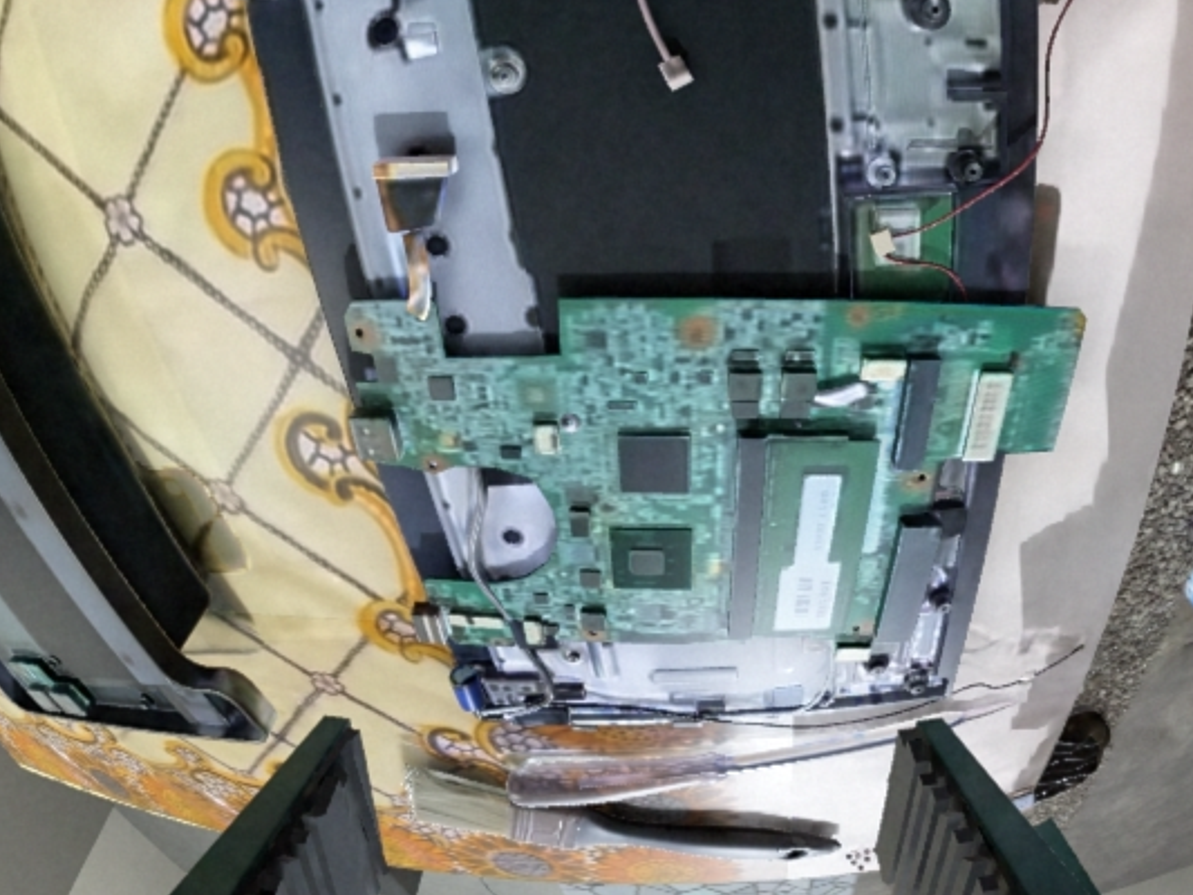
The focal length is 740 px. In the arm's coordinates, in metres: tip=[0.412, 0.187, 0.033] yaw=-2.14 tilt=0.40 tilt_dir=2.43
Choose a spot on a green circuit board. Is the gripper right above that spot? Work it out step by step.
Green circuit board: at (806, 526)
Where the gripper would land: (661, 425)
Gap right in the picture ≈ 0.039 m
Gap up in the picture ≈ -0.027 m
Picture right, in the arm's axes = (cos(yaw), sin(yaw)) = (cos(-2.14), sin(-2.14)) = (-0.539, -0.842)
Picture up, in the arm's axes = (-sin(yaw), cos(yaw)) = (0.842, -0.539)
Move = gap right × picture right + gap up × picture up = 0.039 × (-0.539, -0.842) + (-0.027) × (0.842, -0.539) = (-0.044, -0.018) m
Goal = tip + move = (0.412, 0.187) + (-0.044, -0.018) = (0.368, 0.169) m
Length of the move = √((-0.044)² + (-0.018)²) = 0.048 m
Lined up (within 0.02 m)? 0.048 ≥ 0.02, so no
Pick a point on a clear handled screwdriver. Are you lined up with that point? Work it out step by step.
Clear handled screwdriver: at (551, 788)
Where the gripper would land: (661, 425)
Gap right in the picture ≈ -0.040 m
Gap up in the picture ≈ -0.173 m
Picture right, in the arm's axes = (cos(yaw), sin(yaw)) = (cos(-2.14), sin(-2.14)) = (-0.539, -0.842)
Picture up, in the arm's axes = (-sin(yaw), cos(yaw)) = (0.842, -0.539)
Move = gap right × picture right + gap up × picture up = -0.040 × (-0.539, -0.842) + (-0.173) × (0.842, -0.539) = (-0.124, 0.127) m
Goal = tip + move = (0.412, 0.187) + (-0.124, 0.127) = (0.288, 0.314) m
Length of the move = √((-0.124)² + 0.127²) = 0.177 m
Lined up (within 0.02 m)? 0.177 ≥ 0.02, so no
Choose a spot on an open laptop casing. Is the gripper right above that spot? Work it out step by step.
Open laptop casing: at (480, 5)
Where the gripper would land: (661, 425)
Gap right in the picture ≈ -0.039 m
Gap up in the picture ≈ 0.098 m
Picture right, in the arm's axes = (cos(yaw), sin(yaw)) = (cos(-2.14), sin(-2.14)) = (-0.539, -0.842)
Picture up, in the arm's axes = (-sin(yaw), cos(yaw)) = (0.842, -0.539)
Move = gap right × picture right + gap up × picture up = -0.039 × (-0.539, -0.842) + 0.098 × (0.842, -0.539) = (0.104, -0.020) m
Goal = tip + move = (0.412, 0.187) + (0.104, -0.020) = (0.516, 0.167) m
Length of the move = √(0.104² + (-0.020)²) = 0.106 m
Lined up (within 0.02 m)? 0.106 ≥ 0.02, so no
